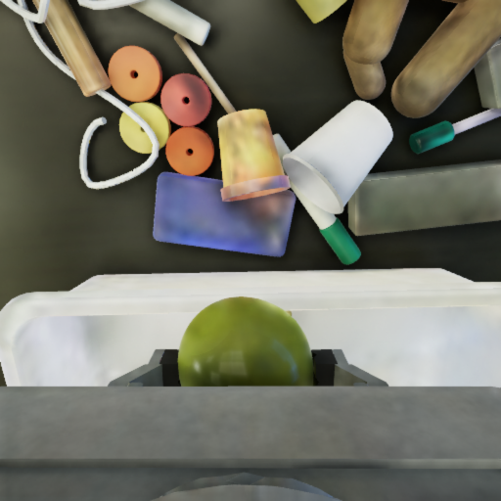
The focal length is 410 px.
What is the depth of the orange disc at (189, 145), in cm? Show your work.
Physical span ≈ 3.6 cm
Edges: (189, 126), (189, 175)
Apparent span = 175 - 126 = 49 px
Distance from the camera = focal length * physical span / apparent span = 410 * 3.6 / 49 = 30.1 cm
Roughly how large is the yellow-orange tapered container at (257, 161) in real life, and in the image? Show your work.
Physical span ≈ 6.6 cm
Edges: (239, 110), (257, 196)
Apparent span = sqrt((257 - 239)^2 + (196 - 110)^2) = 88 px
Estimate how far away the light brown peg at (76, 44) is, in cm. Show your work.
Physical span ≈ 2.0 cm
Edges: (61, 53), (87, 39)
Apparent span = sqrt((87 - 61)^2 + (53 - 39)^2) = 30 px
Distance from the camera = focal length * physical span / apparent span = 410 * 2.0 / 30 = 27.3 cm
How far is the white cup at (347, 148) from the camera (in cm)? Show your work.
Physical span ≈ 7.8 cm
Edges: (303, 193), (382, 114)
Apparent span = sqrt((382 - 303)^2 + (193 - 114)^2) = 112 px
Distance from the camera = focal length * physical span / apparent span = 410 * 7.8 / 112 = 28.6 cm
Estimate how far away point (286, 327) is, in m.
0.17
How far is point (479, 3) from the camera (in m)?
0.26
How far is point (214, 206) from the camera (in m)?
0.32
